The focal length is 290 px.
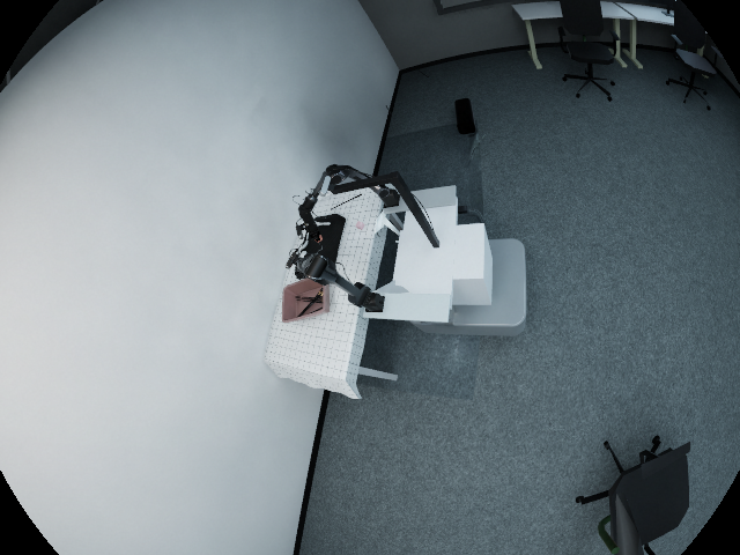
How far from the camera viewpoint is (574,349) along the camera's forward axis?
143.2 cm

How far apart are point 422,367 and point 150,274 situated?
1.709 m

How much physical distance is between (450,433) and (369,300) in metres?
1.092

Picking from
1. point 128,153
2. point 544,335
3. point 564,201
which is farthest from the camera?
point 564,201

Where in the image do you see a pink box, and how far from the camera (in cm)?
(294, 306), 161.7 cm

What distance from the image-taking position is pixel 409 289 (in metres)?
1.331

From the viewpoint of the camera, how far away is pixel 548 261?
5.633 ft

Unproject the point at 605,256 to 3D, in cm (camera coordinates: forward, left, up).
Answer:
(151.0, -161.9, 14.7)

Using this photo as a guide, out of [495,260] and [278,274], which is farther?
[278,274]

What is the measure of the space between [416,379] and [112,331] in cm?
179.3

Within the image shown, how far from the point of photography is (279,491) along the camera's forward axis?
1578 mm

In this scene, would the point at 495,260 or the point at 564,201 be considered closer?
the point at 495,260

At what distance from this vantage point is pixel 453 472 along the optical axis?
148.3cm

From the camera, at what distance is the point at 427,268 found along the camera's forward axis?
1.329m

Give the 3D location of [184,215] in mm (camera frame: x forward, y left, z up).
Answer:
(1170, 899, 300)

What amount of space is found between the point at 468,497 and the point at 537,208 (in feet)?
6.845

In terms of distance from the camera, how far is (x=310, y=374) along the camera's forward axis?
143.2cm

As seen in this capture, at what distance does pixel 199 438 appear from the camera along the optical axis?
115.8cm
